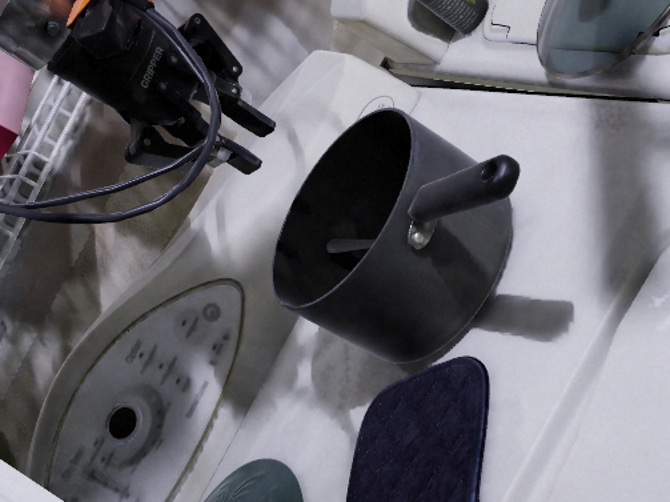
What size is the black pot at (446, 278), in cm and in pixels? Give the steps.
Actual span ≈ 17.7 cm
Opposite edges: (345, 340), (445, 140)
Apparent span = √((445 − 345)² + (340 − 140)²) = 224 px
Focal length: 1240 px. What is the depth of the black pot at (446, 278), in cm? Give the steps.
Depth = focal length × actual span ÷ apparent span = 1240 × 17.7 ÷ 224 = 98.0 cm
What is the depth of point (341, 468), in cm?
104.6
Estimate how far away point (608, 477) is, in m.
0.825
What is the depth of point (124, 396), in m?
1.243
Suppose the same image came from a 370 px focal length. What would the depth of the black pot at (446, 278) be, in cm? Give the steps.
Depth = focal length × actual span ÷ apparent span = 370 × 17.7 ÷ 224 = 29.2 cm
